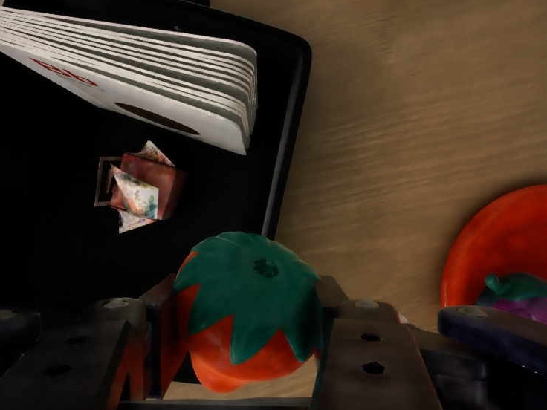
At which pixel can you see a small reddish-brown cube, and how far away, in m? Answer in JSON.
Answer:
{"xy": [137, 188], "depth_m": 0.193}

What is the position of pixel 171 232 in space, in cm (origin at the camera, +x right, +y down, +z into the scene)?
(-6.1, 1.7, 23.2)

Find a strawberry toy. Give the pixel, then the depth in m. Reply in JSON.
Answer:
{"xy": [264, 325], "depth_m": 0.093}

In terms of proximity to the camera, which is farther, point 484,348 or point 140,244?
point 140,244

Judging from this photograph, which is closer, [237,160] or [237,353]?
[237,353]

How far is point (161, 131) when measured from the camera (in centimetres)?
22.8

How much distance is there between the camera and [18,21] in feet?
0.423

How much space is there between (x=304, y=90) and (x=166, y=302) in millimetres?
118

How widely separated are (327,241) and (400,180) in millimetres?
59

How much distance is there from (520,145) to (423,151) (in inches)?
2.46

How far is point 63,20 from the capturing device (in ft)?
0.429

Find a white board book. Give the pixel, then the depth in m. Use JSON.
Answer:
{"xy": [175, 68], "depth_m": 0.131}

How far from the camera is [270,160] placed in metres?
0.235

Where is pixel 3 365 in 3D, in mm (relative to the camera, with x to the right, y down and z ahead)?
(-47, 28, 68)

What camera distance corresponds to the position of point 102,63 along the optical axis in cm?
13.0

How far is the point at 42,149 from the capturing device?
22.3 cm

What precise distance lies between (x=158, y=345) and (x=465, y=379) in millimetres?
62

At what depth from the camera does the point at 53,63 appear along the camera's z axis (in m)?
0.134

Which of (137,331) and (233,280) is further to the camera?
(233,280)

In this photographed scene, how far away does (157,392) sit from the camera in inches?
3.43
